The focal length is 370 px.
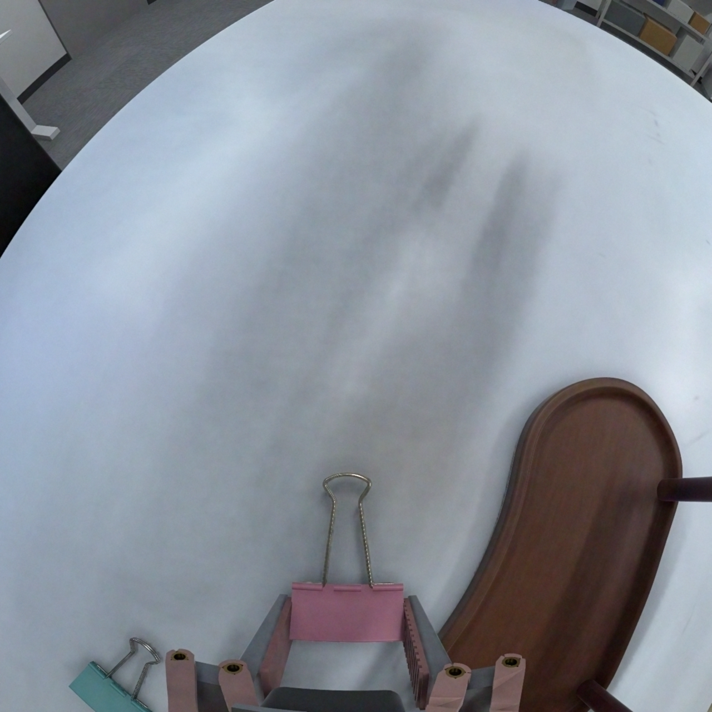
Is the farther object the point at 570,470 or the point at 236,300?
the point at 236,300

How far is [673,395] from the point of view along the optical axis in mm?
184

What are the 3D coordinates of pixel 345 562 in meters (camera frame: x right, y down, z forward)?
(-0.005, 0.102, 0.162)

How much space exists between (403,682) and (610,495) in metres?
0.155

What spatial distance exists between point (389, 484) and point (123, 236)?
0.785 ft

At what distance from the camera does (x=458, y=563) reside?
162mm

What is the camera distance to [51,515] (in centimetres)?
16.2

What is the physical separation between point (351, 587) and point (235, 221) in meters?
0.217

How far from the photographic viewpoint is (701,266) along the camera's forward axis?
21.5 centimetres

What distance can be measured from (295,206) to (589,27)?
654 mm

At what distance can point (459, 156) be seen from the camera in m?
0.233

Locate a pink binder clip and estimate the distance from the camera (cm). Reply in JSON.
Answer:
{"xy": [318, 607], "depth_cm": 13.5}

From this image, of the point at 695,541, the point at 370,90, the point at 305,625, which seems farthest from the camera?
the point at 370,90

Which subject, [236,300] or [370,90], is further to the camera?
[370,90]

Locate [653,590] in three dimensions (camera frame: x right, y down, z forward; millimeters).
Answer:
(194, 153, 148)

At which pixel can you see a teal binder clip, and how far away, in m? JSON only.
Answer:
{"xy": [98, 683], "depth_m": 0.123}

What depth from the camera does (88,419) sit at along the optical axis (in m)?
0.180

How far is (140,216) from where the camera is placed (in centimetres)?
22.0

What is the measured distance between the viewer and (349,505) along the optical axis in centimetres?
17.1
